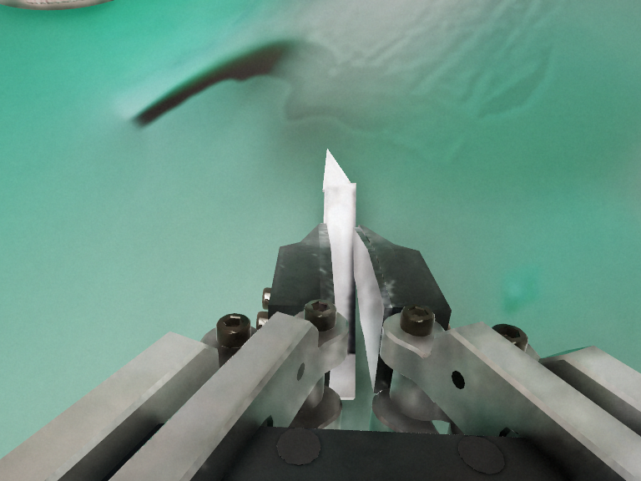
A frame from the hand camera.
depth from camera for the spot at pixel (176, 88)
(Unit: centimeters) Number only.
20.7
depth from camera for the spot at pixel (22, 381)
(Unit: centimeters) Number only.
14.1
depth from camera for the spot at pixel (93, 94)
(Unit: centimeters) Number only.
20.2
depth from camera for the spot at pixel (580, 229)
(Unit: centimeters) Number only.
18.1
